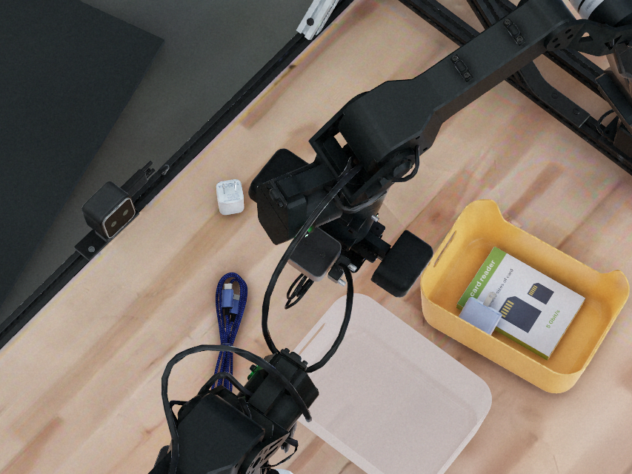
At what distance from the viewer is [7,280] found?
3056 millimetres

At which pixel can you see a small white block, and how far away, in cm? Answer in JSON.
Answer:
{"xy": [235, 204], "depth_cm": 217.4}

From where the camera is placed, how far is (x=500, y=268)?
84.96 inches

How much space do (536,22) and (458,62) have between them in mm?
79

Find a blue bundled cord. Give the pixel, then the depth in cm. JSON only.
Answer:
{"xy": [238, 303], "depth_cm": 214.5}

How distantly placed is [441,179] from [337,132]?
38.6cm

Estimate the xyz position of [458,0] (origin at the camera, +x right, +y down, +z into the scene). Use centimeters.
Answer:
(16.4, -27.4, 231.1)

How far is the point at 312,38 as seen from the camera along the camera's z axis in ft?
7.498

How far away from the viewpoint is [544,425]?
6.894 feet

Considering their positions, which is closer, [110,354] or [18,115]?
[110,354]

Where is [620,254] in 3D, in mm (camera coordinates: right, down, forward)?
(332, 19, 2182)

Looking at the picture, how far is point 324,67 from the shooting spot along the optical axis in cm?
227.3

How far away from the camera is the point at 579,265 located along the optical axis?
6.963 feet

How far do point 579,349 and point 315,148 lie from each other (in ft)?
1.489

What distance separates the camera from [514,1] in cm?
231.1

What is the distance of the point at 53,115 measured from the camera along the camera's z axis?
124.88 inches

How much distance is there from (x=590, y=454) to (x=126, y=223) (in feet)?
1.829

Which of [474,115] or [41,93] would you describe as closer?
[474,115]

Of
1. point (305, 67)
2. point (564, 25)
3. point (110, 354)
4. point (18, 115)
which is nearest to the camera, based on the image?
point (564, 25)

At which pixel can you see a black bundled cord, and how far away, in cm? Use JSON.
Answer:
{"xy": [299, 288], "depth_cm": 201.1}
